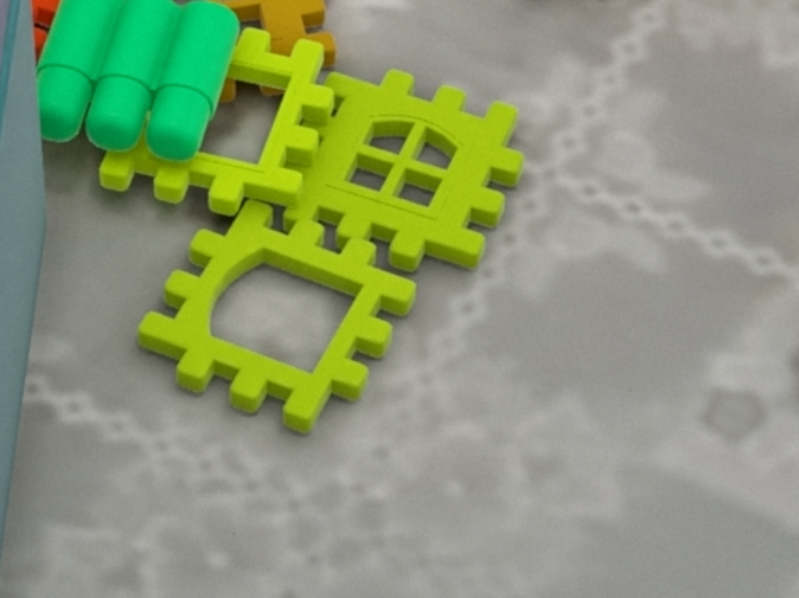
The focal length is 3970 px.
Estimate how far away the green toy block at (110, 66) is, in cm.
97.1
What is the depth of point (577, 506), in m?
0.920
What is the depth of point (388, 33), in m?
1.012
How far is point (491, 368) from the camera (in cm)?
94.5
